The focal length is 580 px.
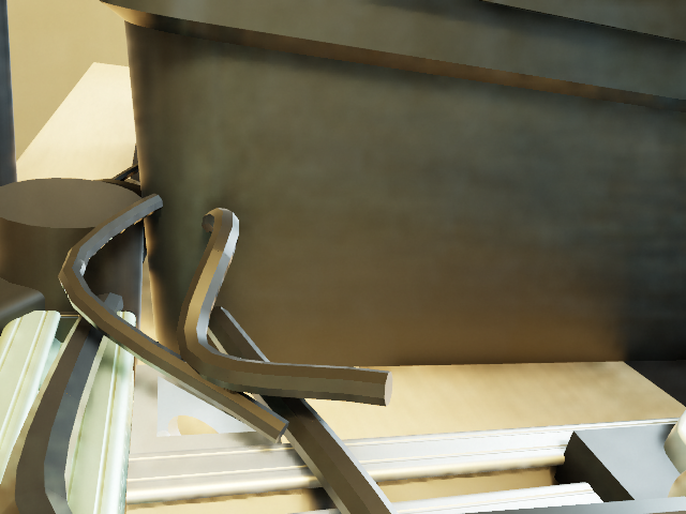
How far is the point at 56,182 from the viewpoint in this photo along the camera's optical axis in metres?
0.215

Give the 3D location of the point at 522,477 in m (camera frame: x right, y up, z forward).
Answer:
(0.052, -0.064, 0.169)

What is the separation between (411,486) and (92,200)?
14.3 centimetres

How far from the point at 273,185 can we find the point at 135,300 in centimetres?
6.8

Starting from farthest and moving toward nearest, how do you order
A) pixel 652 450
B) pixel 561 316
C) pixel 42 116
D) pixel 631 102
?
1. pixel 42 116
2. pixel 561 316
3. pixel 631 102
4. pixel 652 450

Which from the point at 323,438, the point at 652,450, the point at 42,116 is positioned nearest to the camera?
the point at 323,438

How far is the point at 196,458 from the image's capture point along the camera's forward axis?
14.2cm

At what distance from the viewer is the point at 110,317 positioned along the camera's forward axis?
0.486 feet

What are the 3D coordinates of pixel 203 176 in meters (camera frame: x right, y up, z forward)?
(-0.046, 0.027, 0.193)

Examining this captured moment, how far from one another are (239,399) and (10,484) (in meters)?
0.054

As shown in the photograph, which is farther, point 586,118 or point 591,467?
point 586,118

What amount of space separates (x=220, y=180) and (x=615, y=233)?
0.555ft

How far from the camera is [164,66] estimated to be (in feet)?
0.580

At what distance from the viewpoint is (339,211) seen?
21.1 cm

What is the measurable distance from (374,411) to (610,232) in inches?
4.98

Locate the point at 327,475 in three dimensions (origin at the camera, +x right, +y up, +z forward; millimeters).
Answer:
(-4, -50, 132)

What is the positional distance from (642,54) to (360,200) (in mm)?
110

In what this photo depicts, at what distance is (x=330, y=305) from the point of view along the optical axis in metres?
0.233

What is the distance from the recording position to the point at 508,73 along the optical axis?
193 mm

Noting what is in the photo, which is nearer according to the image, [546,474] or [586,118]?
[546,474]

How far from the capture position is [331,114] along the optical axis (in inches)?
7.52

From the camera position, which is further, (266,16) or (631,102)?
(631,102)

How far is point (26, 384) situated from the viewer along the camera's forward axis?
155mm
